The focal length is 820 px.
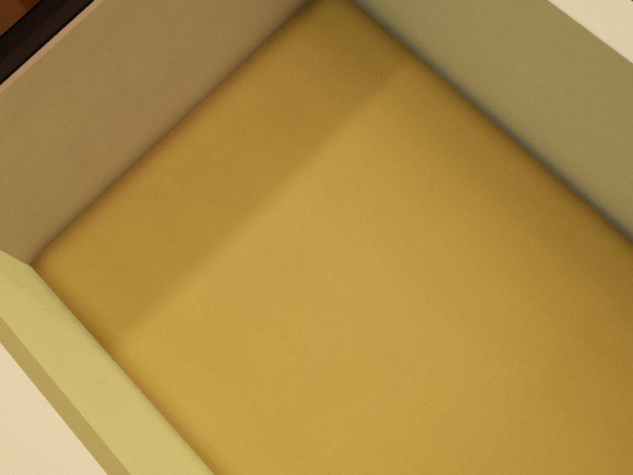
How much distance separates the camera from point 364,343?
262 mm

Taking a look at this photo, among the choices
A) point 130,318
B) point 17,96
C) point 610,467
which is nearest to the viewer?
point 17,96

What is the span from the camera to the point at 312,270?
0.882 ft

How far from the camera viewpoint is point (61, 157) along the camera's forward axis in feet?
0.810

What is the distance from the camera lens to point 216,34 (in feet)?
0.861

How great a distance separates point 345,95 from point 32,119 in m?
0.108

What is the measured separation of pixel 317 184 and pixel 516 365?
87 millimetres

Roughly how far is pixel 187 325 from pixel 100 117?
0.238 ft

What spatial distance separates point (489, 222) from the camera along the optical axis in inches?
10.56

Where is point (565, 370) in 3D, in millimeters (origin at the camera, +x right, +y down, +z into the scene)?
(77, 41, 256)

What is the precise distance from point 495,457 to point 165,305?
0.115 metres

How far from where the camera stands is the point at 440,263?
0.874ft

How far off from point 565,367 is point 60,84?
17.2cm

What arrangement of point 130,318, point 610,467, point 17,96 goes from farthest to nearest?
point 130,318 → point 610,467 → point 17,96

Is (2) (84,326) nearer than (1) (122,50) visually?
No

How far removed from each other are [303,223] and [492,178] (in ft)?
0.210

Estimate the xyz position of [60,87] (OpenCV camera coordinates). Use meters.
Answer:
(-0.071, -0.041, 0.223)

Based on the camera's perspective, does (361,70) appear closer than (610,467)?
No

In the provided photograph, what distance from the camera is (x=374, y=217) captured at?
0.891 feet

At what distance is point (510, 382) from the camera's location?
0.256 meters

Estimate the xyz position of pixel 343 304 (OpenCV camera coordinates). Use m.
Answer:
(0.009, 0.022, 0.265)

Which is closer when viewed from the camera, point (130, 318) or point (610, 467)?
point (610, 467)

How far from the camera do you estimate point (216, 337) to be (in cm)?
26.6
